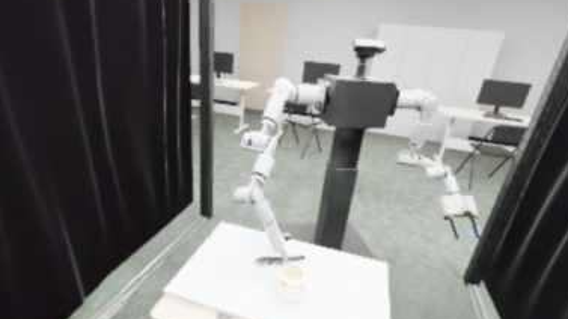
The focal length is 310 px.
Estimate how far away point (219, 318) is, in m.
1.073
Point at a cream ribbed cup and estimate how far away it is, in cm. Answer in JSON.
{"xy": [290, 289], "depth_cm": 110.7}
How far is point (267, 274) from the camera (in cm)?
125.6
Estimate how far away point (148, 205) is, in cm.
218.4
